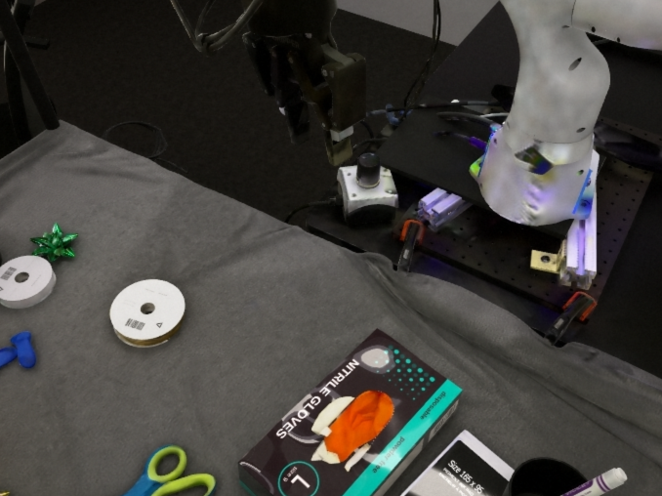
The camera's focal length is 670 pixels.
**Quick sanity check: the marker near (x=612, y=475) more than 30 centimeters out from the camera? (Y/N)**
Y

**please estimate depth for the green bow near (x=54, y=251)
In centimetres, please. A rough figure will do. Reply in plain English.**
The green bow near (x=54, y=251) sits 99 centimeters from the camera.

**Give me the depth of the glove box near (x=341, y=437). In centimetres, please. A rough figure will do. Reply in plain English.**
The picture puts the glove box near (x=341, y=437) at a depth of 75 centimeters.

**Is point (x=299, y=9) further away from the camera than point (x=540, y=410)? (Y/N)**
N

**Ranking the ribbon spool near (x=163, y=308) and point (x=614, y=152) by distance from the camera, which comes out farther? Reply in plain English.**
Of the ribbon spool near (x=163, y=308) and point (x=614, y=152), the one sitting further away is point (x=614, y=152).

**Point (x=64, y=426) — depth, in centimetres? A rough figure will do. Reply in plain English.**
Point (x=64, y=426) sits 81 centimeters from the camera.

